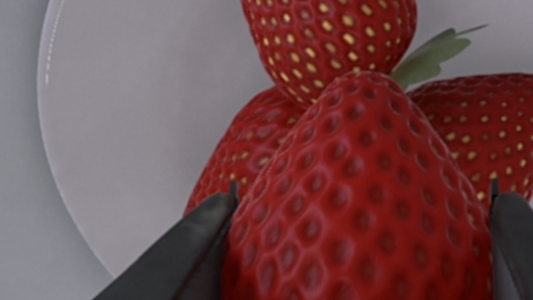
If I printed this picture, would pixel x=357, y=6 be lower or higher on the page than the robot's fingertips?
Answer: higher
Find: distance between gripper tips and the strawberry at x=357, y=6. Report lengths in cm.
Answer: 4.1 cm
